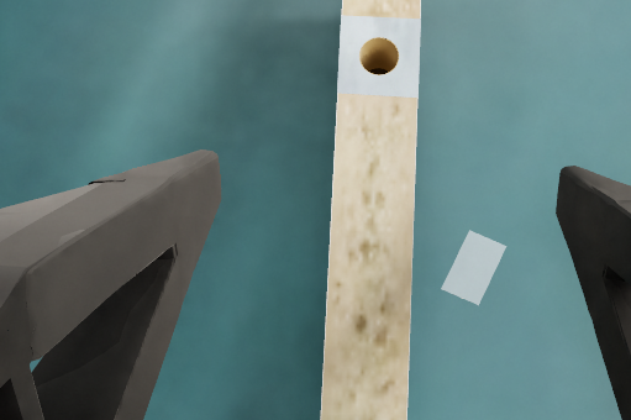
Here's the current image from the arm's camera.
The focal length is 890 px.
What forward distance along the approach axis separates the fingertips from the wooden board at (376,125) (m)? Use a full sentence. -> Depth-wise, along the approach, the wooden board lies in front of the fingers by 0.018 m.
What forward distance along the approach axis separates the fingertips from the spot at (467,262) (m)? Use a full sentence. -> Depth-wise, along the approach, the spot at (467,262) lies in front of the fingers by 0.042 m.
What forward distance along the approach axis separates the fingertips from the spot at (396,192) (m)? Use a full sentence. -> Depth-wise, along the approach, the spot at (396,192) lies in front of the fingers by 0.009 m.
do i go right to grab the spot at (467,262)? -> yes
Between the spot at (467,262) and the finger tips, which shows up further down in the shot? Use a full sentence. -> In the shot, the spot at (467,262) appears further down.
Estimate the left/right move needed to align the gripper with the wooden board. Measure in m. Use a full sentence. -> Measured left/right from the fingertips, the wooden board sits 0.003 m left.
